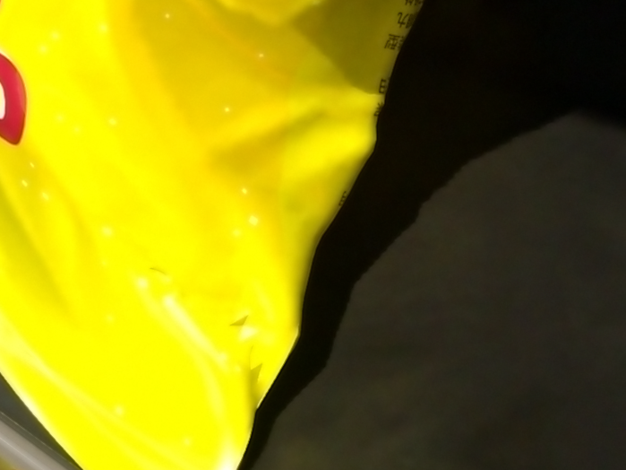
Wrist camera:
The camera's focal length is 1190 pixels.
Q1. Quick check: how far is the spot at pixel column 216, row 210 from the spot at pixel column 432, row 338? Answer in inches. No need to be exact. Tell me briefly.
A1. Around 3 in, point to point.

Q2. is the spot at pixel column 533, row 355 further away than 8 in from cam
A2. yes

Q3. The spot at pixel column 179, row 446 or the spot at pixel column 624, row 0: which one is farther away from the camera? Answer in a sentence.
A3. The spot at pixel column 624, row 0 is further away.

Q4. How far off is the spot at pixel column 432, row 338 from whoever took this picture? Answer in inches. No need to be exact. Answer in a sentence.
A4. It's 12 in away.

Q5. Depth to the spot at pixel column 551, row 384, please. Answer in inches. No need to be exact. Tell me briefly.
A5. Roughly 11 in.

Q6. From where this photo was taken, how far away is the spot at pixel column 205, row 251? Answer in inches. No need to be exact. Tell me briefly.
A6. 10 in, roughly.

Q7. Does the gap between the lens and the spot at pixel column 216, row 210 exceed 5 in?
A7. yes

Q8. How much is the distance from the spot at pixel column 179, row 446 to the spot at pixel column 551, row 384? Answer in inches. No need to be exact. Tell me briefly.
A8. Straight line: 3 in.

